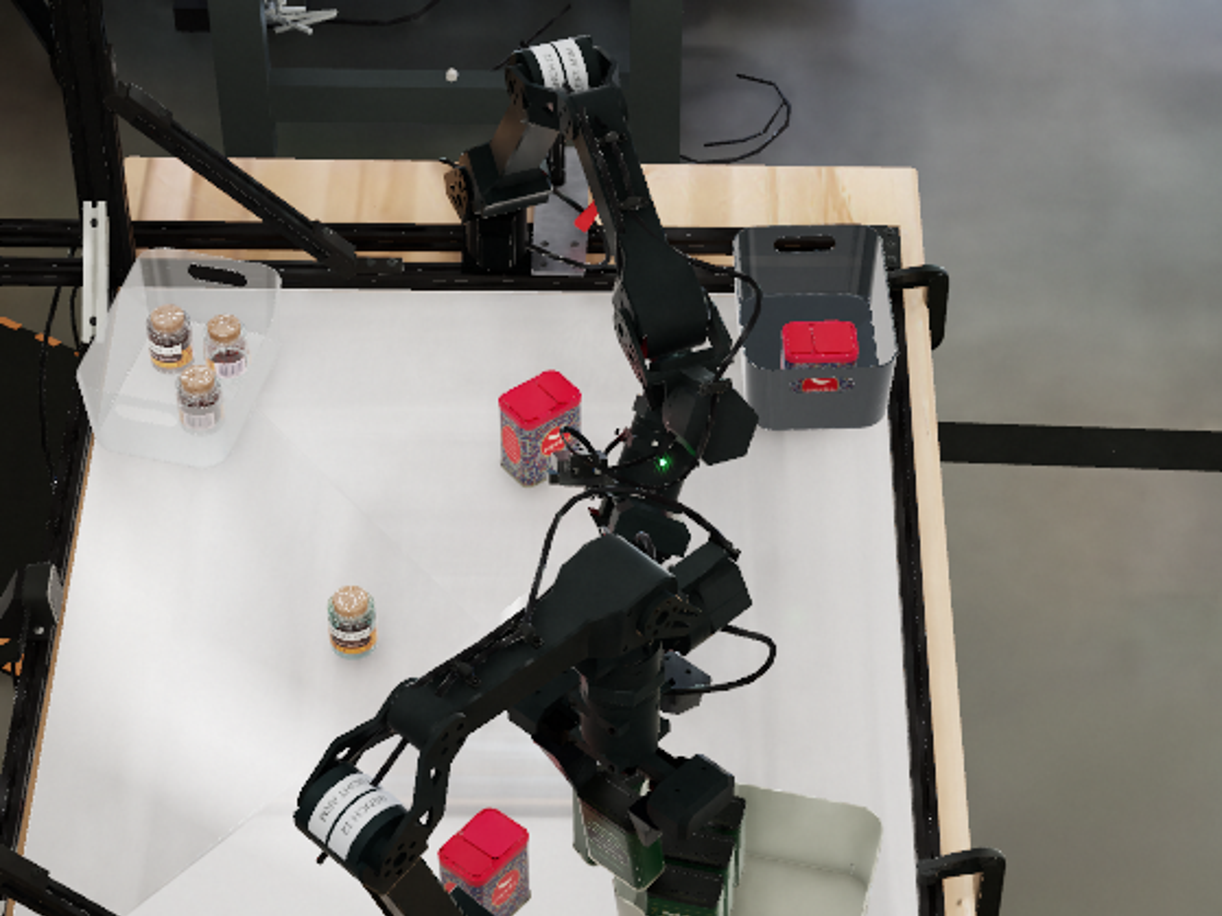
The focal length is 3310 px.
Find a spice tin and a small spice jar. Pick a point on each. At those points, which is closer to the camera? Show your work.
Spice tin: pixel (608, 825), depth: about 246.2 cm
Small spice jar: pixel (180, 353), depth: about 300.5 cm
Comparison: 246.2 < 300.5
Answer: spice tin
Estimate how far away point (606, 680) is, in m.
2.331
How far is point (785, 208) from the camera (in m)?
3.207
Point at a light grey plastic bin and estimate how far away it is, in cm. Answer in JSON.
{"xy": [812, 862], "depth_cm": 264.3}
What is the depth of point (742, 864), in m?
2.631
